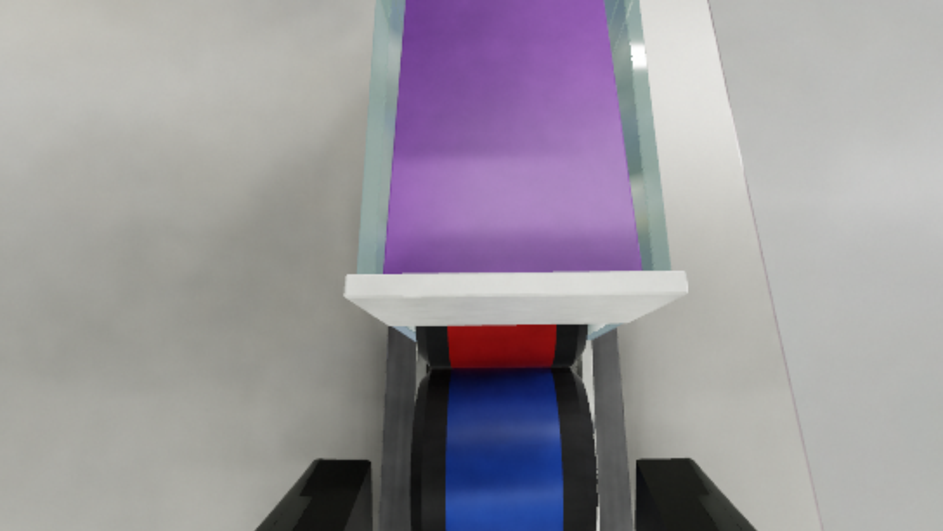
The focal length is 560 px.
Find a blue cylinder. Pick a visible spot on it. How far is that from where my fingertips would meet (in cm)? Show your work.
Where the fingertips would meet: at (504, 502), depth ≈ 11.4 cm
Blue cylinder: at (519, 500), depth ≈ 10.5 cm
Forward = object depth - fingertip depth = 10.5 - 11.4 = -0.9 cm
Right of the fingertips ≈ 0.3 cm
Down from the fingertips ≈ -0.6 cm
Total distance = sqrt(forward^2 + right^2 + down^2) = sqrt((-0.9)^2 + 0.3^2 + (-0.6)^2) = 1.1 cm
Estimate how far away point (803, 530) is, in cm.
14.9
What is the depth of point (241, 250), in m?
0.173
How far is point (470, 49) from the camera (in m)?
0.104
